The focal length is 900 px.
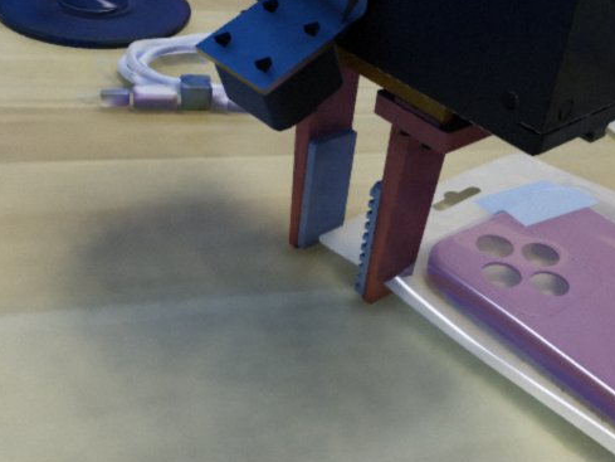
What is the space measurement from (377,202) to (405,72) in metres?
0.053

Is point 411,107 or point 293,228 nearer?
point 411,107

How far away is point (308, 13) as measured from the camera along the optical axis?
23.0 cm

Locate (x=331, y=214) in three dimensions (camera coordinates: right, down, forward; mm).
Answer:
(8, -6, 306)

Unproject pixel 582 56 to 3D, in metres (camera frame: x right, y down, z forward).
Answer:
(0.061, -0.039, 0.194)

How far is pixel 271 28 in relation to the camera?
229 mm

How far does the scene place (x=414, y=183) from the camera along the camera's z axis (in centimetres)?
26.3

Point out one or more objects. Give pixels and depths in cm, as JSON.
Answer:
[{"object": "white coiled cable", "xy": [194, 96], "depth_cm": 37.3}]

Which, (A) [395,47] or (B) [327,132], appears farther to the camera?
(B) [327,132]

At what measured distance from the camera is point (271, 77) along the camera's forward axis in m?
0.218

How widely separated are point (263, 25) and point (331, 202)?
8.5 centimetres

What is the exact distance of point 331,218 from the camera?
1.006ft

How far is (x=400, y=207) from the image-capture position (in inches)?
10.45

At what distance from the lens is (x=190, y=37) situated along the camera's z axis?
0.413 metres

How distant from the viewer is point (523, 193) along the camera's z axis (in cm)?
34.0

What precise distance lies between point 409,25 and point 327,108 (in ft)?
0.219
